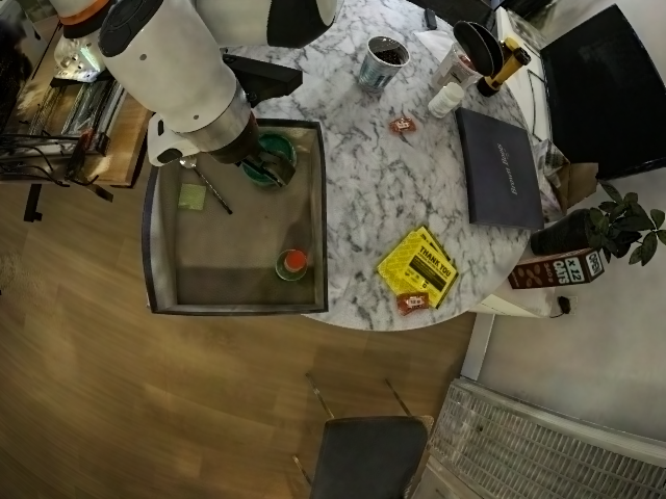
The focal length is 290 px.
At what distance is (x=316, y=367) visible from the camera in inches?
48.76

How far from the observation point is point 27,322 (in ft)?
2.948

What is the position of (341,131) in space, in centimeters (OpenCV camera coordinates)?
(1.9, -25.4, 58.6)

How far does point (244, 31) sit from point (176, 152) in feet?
0.482

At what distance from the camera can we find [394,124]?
0.609 meters

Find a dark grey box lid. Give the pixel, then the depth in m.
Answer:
[507,169], 0.649 m

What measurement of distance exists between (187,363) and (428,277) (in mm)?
1101

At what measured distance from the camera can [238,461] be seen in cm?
109.2

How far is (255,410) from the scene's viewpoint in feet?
3.776

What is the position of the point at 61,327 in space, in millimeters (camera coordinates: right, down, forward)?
(-1377, 399, 965)

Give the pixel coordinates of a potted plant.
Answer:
(572, 236)

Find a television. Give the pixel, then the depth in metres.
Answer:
(611, 81), 0.601 metres

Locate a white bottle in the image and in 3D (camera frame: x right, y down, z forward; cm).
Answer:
(438, 106), at (25.7, -34.8, 61.1)

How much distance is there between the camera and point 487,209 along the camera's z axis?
2.017 ft

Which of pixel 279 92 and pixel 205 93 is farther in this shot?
pixel 279 92

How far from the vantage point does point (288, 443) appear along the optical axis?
115.9 centimetres

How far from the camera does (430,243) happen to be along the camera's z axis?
59.6 cm

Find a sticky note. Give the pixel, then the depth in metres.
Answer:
(197, 195), 0.500 metres

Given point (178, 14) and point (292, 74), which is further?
point (292, 74)

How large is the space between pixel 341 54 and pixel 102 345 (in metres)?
1.531

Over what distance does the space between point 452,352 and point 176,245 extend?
1.422m

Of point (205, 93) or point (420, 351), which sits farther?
point (420, 351)

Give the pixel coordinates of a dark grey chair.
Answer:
(391, 468)
